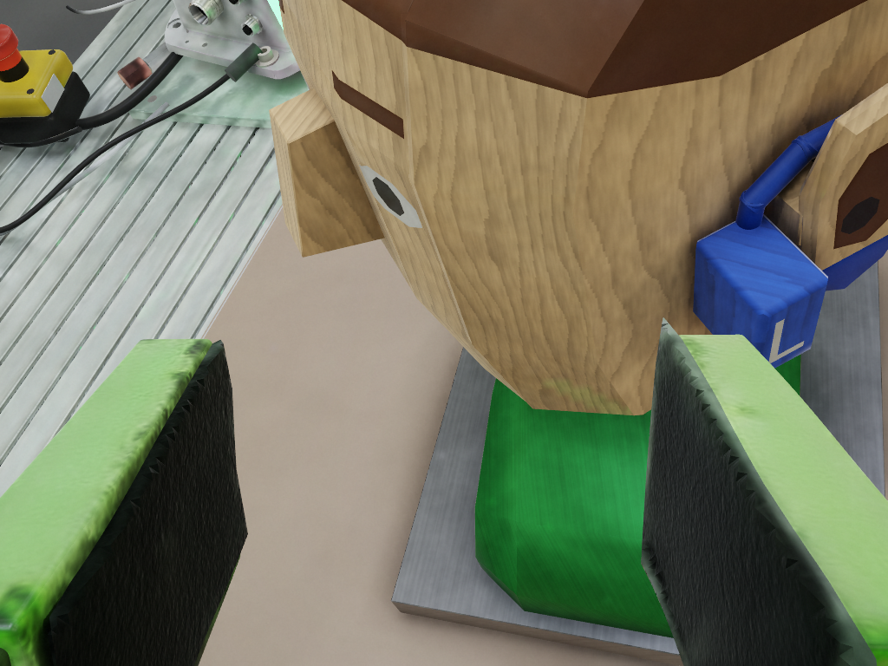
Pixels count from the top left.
Camera frame vertical offset sign from the tool axis for the spot at <422, 90>	Up
Image-frame vertical shift to point the gripper at the spot at <291, 587>	Down
end effector approach distance the spot at <422, 90>	7 centimeters
pre-approach fingertip alignment for the spot at <665, 10>	3 centimeters right, 3 centimeters up
the spot at <291, 587> offset from gripper (L/R)	6 centimeters left
